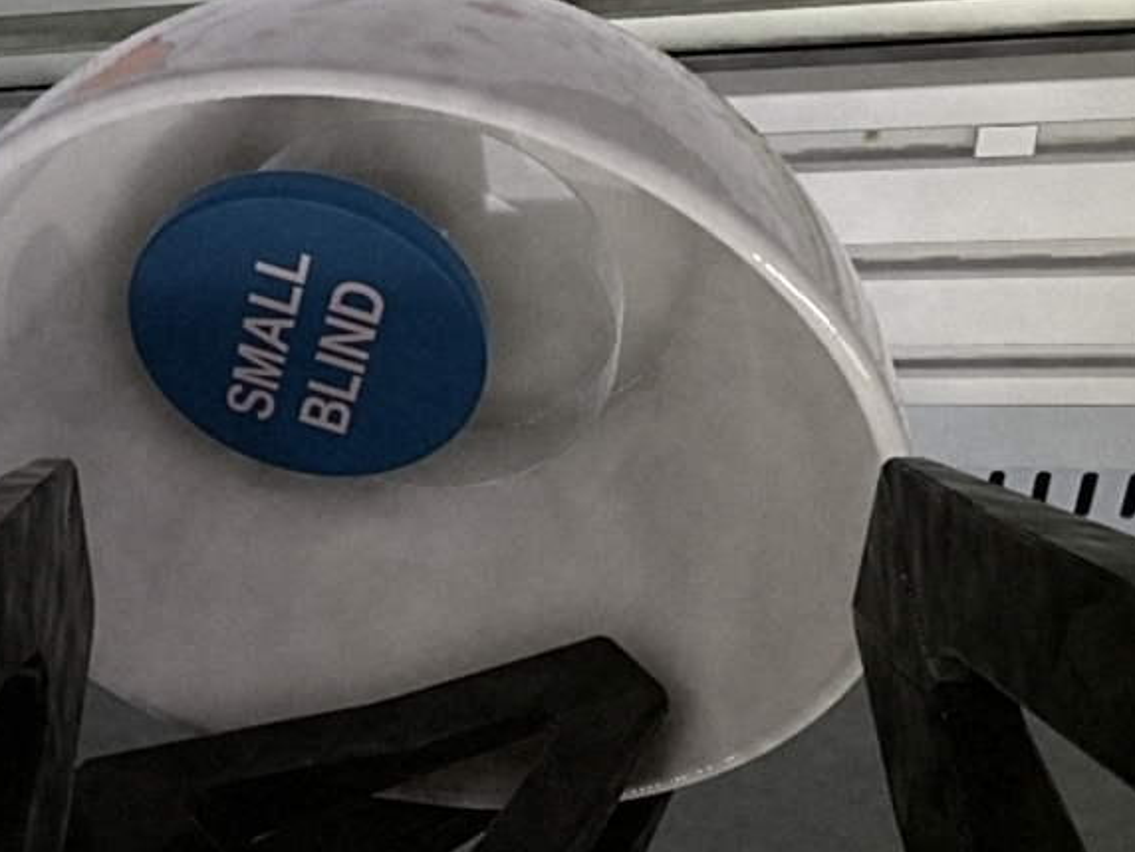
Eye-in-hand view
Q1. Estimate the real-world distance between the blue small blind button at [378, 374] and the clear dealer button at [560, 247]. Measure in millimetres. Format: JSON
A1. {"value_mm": 30}

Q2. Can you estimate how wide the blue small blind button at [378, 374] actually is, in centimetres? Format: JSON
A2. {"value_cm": 4.8}

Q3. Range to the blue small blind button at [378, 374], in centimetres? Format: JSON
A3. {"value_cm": 19.2}

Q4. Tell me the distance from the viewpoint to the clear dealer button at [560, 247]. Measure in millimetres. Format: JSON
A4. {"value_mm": 180}

